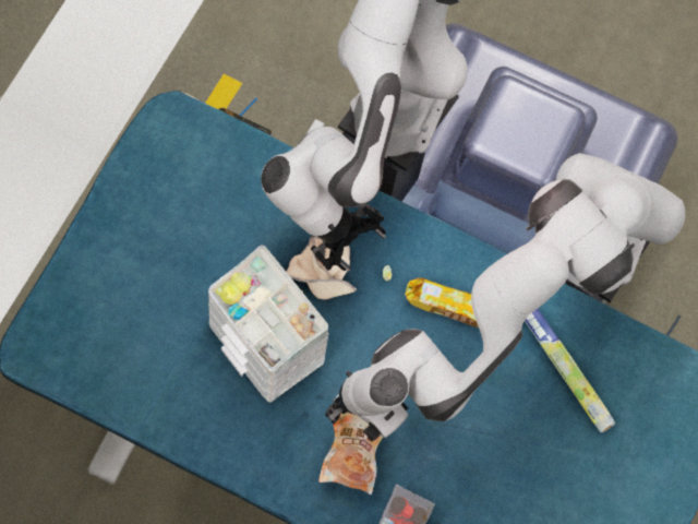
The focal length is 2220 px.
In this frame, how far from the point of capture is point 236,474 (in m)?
4.362

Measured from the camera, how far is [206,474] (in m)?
4.358

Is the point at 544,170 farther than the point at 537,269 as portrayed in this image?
Yes

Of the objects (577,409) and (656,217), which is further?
(577,409)

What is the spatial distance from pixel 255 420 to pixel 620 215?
2.953 feet

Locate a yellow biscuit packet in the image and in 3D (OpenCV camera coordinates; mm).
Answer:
[446,299], at (196, 76, 4464)

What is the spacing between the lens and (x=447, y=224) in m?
4.565

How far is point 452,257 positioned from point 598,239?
2.261ft

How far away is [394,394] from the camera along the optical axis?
397.9 cm

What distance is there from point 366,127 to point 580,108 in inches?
34.86

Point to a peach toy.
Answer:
(302, 321)

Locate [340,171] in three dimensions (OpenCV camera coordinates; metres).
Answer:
(-0.015, -0.162, 3.995)

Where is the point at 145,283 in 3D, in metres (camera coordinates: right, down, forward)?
(-0.410, 0.043, 4.479)

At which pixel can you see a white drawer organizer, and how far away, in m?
(272, 386), 4.308 m

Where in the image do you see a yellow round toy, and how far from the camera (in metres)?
[238,286], 4.226 metres

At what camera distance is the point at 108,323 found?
444.6 centimetres

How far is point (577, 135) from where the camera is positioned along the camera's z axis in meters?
4.635

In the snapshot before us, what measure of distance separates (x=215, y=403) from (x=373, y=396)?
529mm

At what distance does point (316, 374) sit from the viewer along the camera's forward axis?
4440mm

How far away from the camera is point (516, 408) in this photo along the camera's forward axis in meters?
4.444

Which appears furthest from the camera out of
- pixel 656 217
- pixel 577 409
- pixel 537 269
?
pixel 577 409
